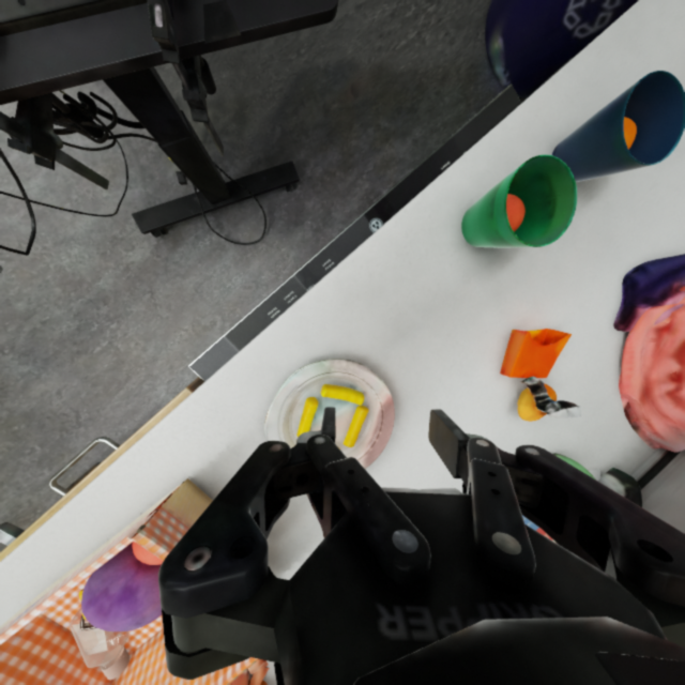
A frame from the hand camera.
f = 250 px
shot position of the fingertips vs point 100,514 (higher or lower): Higher
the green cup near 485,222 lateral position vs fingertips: Right 12.4 cm
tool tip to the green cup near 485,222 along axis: 11.9 cm
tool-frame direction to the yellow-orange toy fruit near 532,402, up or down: Down
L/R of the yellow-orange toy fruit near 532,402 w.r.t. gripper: Right
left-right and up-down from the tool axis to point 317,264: Left 5.6 cm, up 12.5 cm
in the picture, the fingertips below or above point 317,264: Below
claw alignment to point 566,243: Right 28.2 cm, up 15.3 cm
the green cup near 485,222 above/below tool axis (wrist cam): Up 15.6 cm
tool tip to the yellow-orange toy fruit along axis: 16.2 cm
